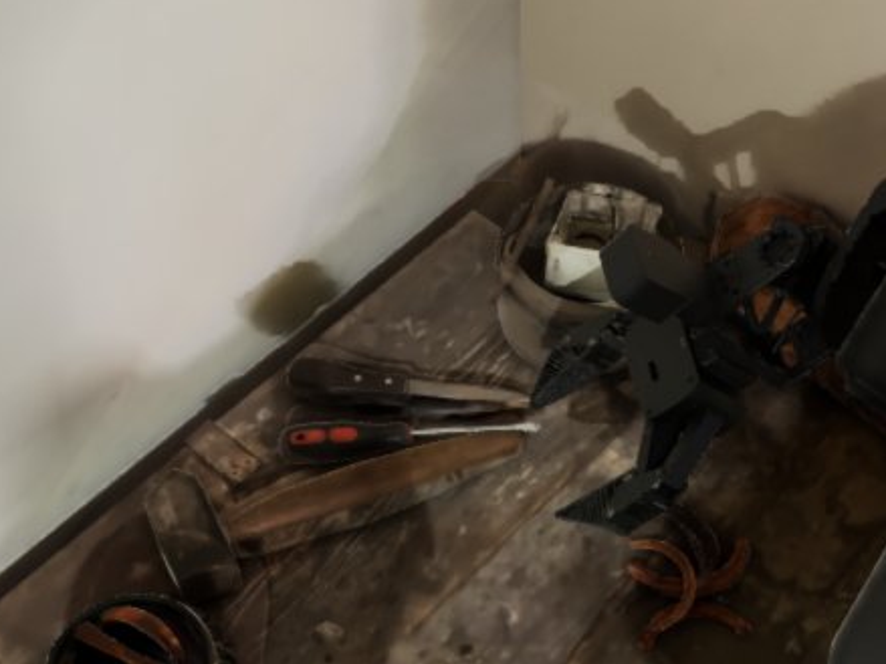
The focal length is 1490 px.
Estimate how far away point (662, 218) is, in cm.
123.1
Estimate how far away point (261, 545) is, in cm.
116.8
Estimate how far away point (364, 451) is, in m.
1.21
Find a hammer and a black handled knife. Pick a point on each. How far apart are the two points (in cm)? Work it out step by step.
Hammer: at (390, 493), depth ≈ 117.9 cm
Black handled knife: at (317, 380), depth ≈ 124.7 cm
Gap across the image ≈ 10.7 cm
Depth gap = 124.7 − 117.9 = 6.8 cm
Total distance = √(gap across the image² + depth gap²) = √(10.7² + 6.8²) = 12.7 cm
